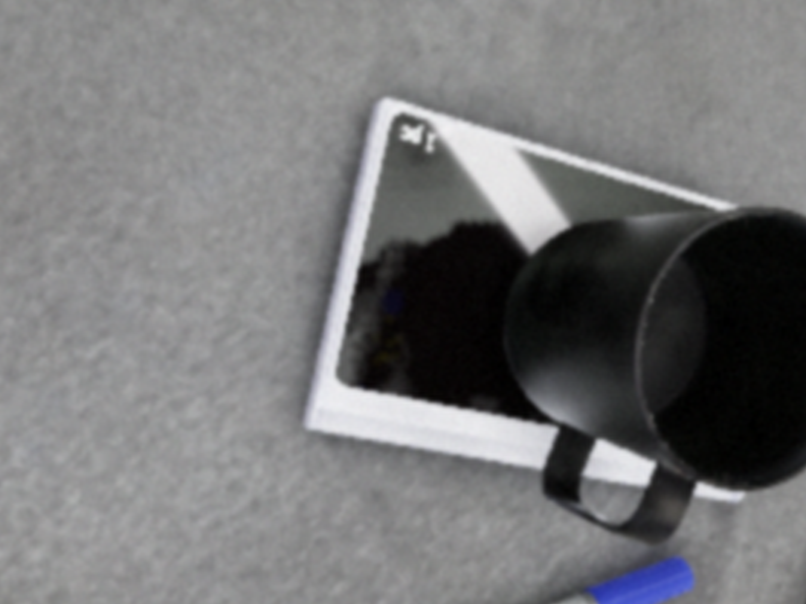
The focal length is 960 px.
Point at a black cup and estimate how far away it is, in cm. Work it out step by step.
Position in the image: (606, 346)
Edge pixels: (656, 213), (730, 490)
Apparent span = √((730 - 656)² + (490 - 213)²) = 287 px
Real span ≈ 8.7 cm
Depth = focal length · real span / apparent span = 960 · 8.7 / 287 = 29.1 cm
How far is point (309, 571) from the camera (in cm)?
36.5
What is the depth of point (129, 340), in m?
0.335
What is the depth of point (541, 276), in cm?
33.2
